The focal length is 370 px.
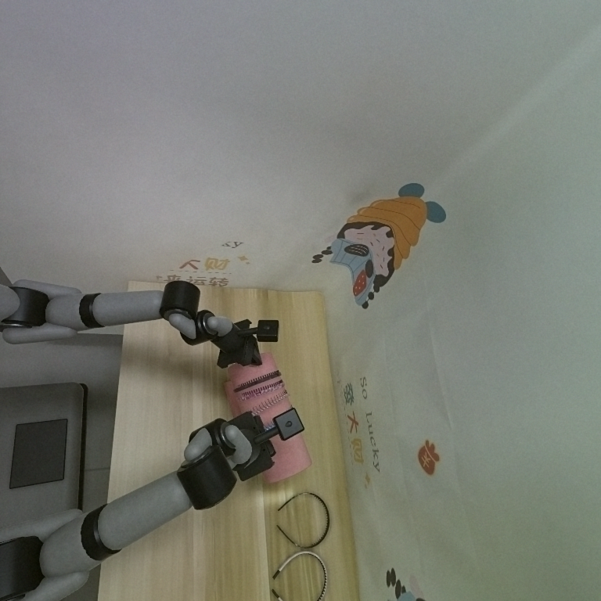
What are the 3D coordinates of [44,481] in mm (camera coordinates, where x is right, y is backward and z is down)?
(-847, -1207, 598)

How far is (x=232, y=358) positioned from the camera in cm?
73.6

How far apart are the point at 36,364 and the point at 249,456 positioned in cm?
135.3

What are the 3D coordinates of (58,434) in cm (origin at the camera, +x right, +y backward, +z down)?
(-84.1, -126.9, 46.6)

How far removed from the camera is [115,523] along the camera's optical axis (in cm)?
47.2

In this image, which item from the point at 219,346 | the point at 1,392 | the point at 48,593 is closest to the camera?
the point at 48,593

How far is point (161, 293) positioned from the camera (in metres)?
0.651

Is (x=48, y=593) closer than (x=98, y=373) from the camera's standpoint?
Yes

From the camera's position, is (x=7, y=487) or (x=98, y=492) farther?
(x=98, y=492)

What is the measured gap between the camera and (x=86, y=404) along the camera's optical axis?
56.21 inches

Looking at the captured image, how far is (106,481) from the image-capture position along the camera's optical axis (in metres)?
1.425

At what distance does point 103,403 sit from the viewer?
1.525 m

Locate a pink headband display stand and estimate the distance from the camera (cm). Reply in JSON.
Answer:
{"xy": [238, 372], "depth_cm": 84.4}

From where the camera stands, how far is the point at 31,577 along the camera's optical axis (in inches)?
18.15

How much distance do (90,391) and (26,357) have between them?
0.936 feet

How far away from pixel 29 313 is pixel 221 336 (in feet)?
1.067

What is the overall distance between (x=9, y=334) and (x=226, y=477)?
45.6cm

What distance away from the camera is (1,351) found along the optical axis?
4.801 feet
